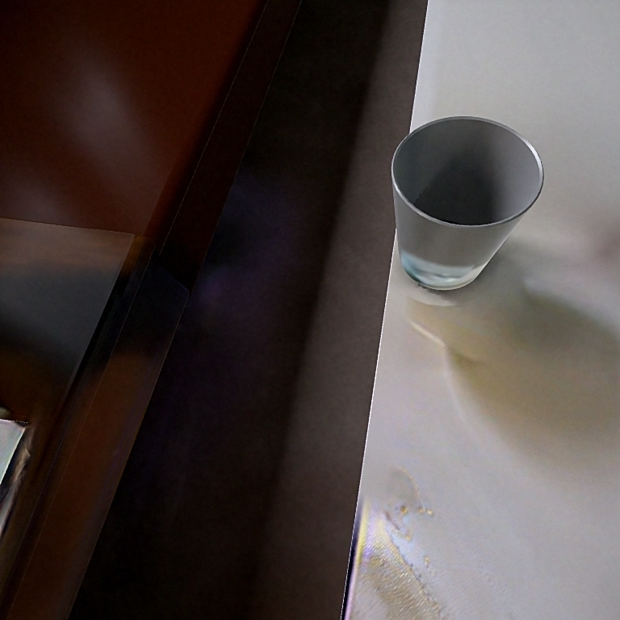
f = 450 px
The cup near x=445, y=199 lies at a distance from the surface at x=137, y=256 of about 38 centimetres.
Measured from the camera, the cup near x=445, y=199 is 36 centimetres away.
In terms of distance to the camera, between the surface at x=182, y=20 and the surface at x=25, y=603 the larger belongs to the surface at x=182, y=20.
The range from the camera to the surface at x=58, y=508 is 50 centimetres.
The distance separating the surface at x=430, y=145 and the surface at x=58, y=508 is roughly 53 centimetres.
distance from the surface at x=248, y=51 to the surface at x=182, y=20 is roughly 12 centimetres
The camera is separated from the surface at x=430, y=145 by 32 centimetres.
